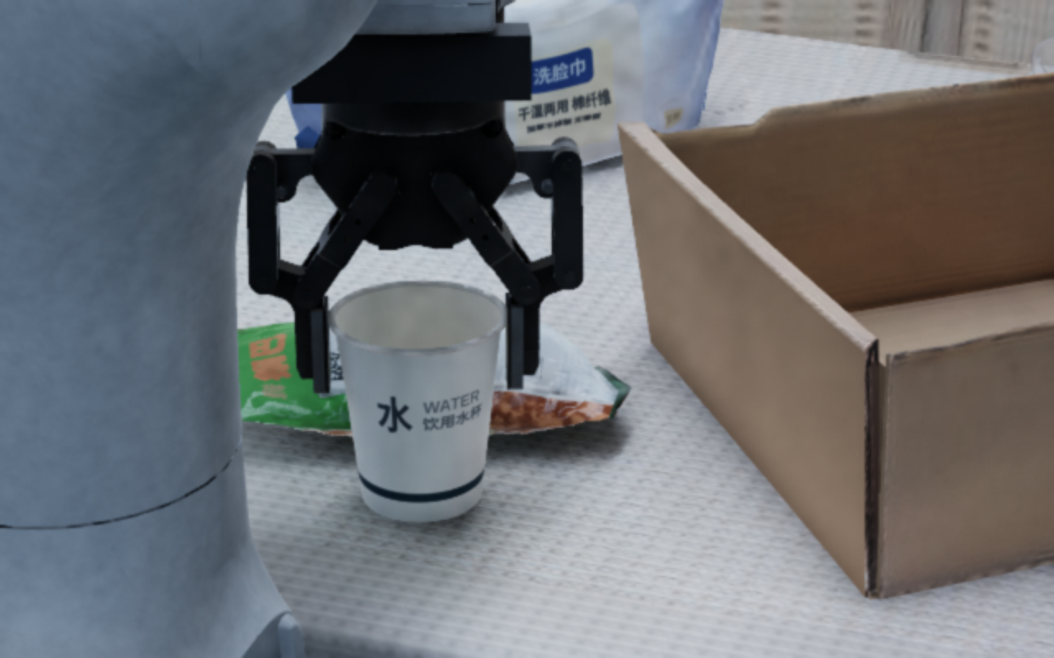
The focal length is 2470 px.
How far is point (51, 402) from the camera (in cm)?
71.7
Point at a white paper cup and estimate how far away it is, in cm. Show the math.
Pixel: (419, 400)
Edge pixels: (417, 279), (417, 522)
Size in the image = 522 - 279 = 243 px
True size ≈ 10.5 cm
Distance = focal length · true size / size in the image = 2470 · 10.5 / 243 = 106.7 cm
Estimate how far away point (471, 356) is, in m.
1.016
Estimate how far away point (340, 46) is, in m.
0.660
